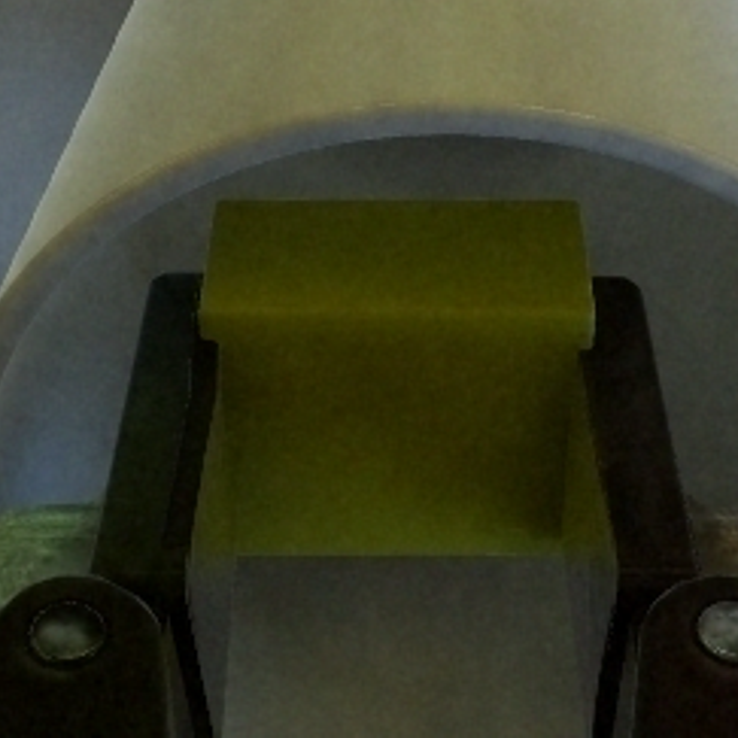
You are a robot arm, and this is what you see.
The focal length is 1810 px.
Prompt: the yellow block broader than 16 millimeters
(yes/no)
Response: yes

